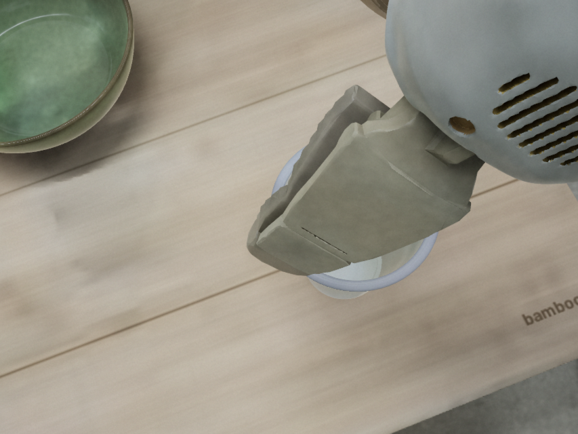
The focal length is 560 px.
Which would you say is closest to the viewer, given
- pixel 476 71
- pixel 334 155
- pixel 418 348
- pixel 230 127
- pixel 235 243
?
pixel 476 71

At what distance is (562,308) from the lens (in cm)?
44.2

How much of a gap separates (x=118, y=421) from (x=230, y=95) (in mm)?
296

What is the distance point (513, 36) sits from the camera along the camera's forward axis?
0.113 metres

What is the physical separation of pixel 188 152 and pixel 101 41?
5.63 inches

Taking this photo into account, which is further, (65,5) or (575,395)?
(575,395)

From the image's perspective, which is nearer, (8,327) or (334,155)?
(334,155)

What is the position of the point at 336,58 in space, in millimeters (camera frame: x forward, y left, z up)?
(526, -44, 149)

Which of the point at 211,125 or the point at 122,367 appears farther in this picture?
the point at 211,125

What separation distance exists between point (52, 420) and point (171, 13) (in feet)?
1.266

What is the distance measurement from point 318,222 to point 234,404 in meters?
0.281

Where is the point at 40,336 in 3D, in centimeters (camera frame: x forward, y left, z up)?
(44.8, 20.2, -9.7)

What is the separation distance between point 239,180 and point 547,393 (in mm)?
631

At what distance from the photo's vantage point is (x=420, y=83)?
136mm

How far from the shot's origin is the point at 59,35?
53.1 cm

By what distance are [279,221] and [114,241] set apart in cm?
31.4

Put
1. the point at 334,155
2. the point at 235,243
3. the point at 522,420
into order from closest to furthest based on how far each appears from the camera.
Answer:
the point at 334,155, the point at 235,243, the point at 522,420

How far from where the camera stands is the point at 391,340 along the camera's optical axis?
0.438m

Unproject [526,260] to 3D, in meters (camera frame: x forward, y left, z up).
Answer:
(0.456, -0.190, -0.035)

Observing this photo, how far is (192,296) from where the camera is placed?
455 mm

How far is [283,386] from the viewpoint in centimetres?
42.9

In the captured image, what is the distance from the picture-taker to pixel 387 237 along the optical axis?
0.187m

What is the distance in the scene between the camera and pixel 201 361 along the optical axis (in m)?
0.438
